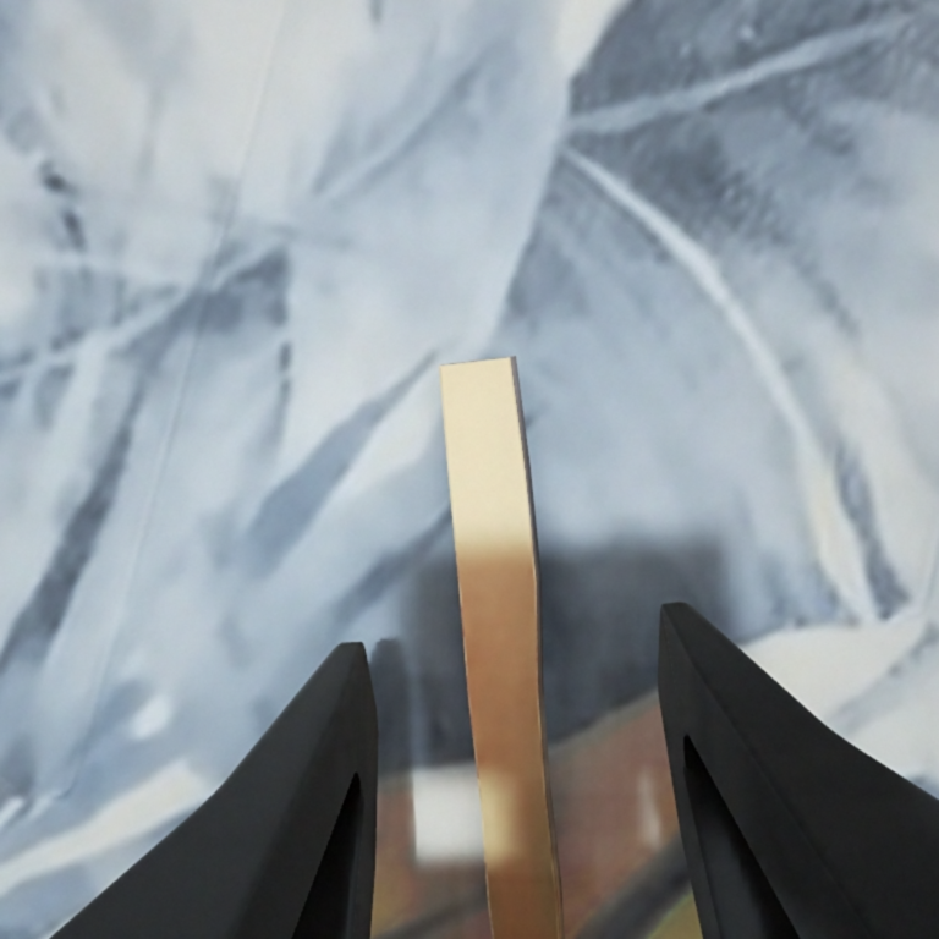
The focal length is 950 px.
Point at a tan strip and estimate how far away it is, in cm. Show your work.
Position in the image: (470, 416)
Endpoints: (464, 653), (542, 646)
Span in the image = sqrt((542 - 464)**2 + (653 - 646)**2) = 78 px
Real span ~ 1.1 cm
Distance = focal length * real span / span in the image = 950 * 1.1 / 78 = 13.4 cm
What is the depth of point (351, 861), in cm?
10.0
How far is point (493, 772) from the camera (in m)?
0.135
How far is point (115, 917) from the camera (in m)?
0.064
